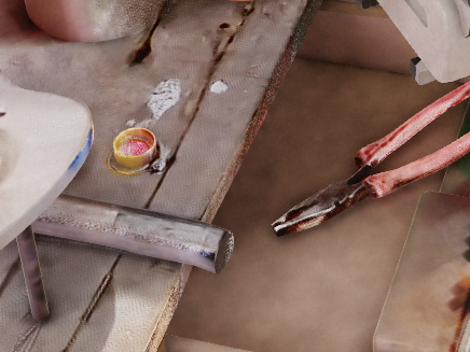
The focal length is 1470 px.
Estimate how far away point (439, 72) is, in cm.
107.0
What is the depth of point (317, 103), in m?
1.315
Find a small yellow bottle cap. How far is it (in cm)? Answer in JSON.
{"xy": [127, 149], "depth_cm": 112.9}
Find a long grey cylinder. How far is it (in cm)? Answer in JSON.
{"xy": [83, 219], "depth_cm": 104.9}
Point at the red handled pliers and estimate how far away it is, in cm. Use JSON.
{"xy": [303, 215], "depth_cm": 119.9}
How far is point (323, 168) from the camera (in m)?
1.255
